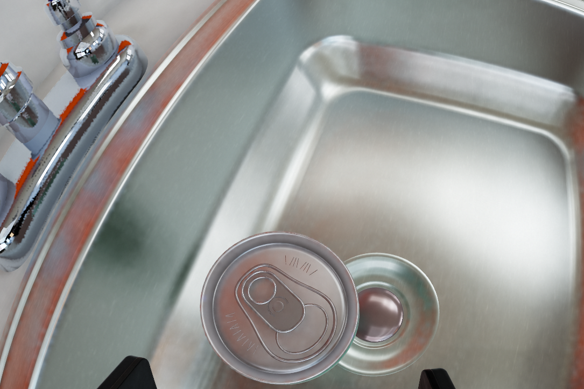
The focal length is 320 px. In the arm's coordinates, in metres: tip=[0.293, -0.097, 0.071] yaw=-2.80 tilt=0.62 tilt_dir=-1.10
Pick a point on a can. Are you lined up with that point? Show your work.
Can: at (273, 285)
Spot straight below the gripper: (287, 376)
Error right in the image ≈ -0.005 m
Error up in the image ≈ 0.030 m
Image right, in the arm's axes = (cos(yaw), sin(yaw)) = (cos(-2.80), sin(-2.80)) = (-0.942, -0.335)
Image up, in the arm's axes = (-sin(yaw), cos(yaw)) = (0.335, -0.942)
Move = error right × image right + error up × image up = -0.005 × (-0.942, -0.335) + 0.030 × (0.335, -0.942) = (0.015, -0.027) m
Goal = tip + move = (0.293, -0.097) + (0.015, -0.027) = (0.308, -0.124) m
Length of the move = √(0.015² + (-0.027)²) = 0.031 m
Lined up (within 0.02 m)? 0.031 ≥ 0.02, so no
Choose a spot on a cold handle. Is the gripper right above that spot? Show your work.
Cold handle: at (82, 34)
Spot straight below the gripper: (287, 376)
Error right in the image ≈ -0.109 m
Error up in the image ≈ 0.132 m
Image right, in the arm's axes = (cos(yaw), sin(yaw)) = (cos(-2.80), sin(-2.80)) = (-0.942, -0.335)
Image up, in the arm's axes = (-sin(yaw), cos(yaw)) = (0.335, -0.942)
Move = error right × image right + error up × image up = -0.109 × (-0.942, -0.335) + 0.132 × (0.335, -0.942) = (0.147, -0.088) m
Goal = tip + move = (0.293, -0.097) + (0.147, -0.088) = (0.440, -0.185) m
Length of the move = √(0.147² + (-0.088)²) = 0.171 m
Lined up (within 0.02 m)? 0.171 ≥ 0.02, so no
